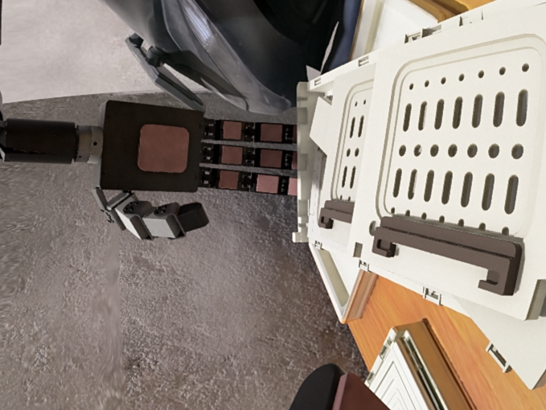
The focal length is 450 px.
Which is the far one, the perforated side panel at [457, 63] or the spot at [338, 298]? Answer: Looks like the spot at [338, 298].
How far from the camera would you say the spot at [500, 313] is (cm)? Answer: 23.9 cm or so.
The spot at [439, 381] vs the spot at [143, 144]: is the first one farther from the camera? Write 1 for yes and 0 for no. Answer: 0
